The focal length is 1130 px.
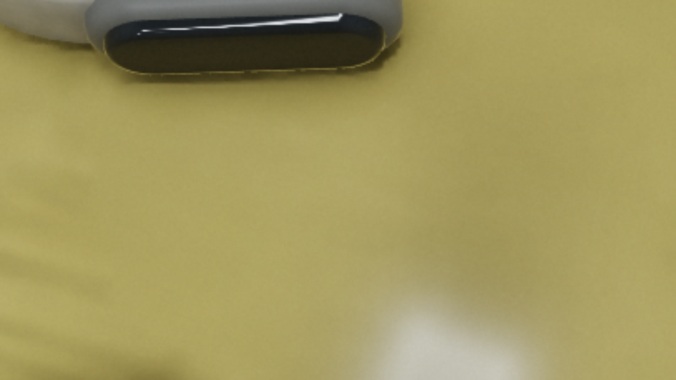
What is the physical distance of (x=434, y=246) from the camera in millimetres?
178

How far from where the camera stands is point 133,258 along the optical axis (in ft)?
0.58

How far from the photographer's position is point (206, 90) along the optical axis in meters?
0.19

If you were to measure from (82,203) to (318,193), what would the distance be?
37mm

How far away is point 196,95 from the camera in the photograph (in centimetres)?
18.6

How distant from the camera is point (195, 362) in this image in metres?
0.17

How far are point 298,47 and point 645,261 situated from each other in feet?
0.21

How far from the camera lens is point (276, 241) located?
0.18 m

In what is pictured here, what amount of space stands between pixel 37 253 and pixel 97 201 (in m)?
0.01

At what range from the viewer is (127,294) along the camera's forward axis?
176mm

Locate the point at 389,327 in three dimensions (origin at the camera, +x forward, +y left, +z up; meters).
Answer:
(0.174, -0.008, -0.021)

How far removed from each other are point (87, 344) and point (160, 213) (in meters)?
0.02

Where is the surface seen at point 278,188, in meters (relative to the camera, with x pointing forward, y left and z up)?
(0.181, 0.010, 0.000)

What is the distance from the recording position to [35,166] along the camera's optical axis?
183mm

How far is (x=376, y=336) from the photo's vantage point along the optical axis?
6.84 inches

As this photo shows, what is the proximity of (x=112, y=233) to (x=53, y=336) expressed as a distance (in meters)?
0.02

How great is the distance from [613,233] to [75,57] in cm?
9.2

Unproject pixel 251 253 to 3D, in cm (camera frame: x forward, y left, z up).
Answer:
(17.8, 1.4, -1.0)
